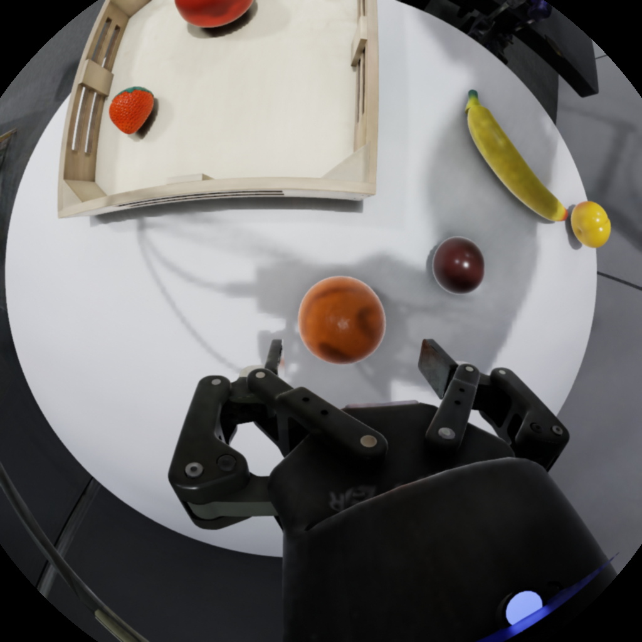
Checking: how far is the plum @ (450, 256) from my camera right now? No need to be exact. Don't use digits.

Twenty-one centimetres

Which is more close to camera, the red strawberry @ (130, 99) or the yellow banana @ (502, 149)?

The red strawberry

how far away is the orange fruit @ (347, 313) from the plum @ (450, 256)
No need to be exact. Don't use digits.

Eleven centimetres

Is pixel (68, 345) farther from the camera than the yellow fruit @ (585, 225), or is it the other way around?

Pixel (68, 345)

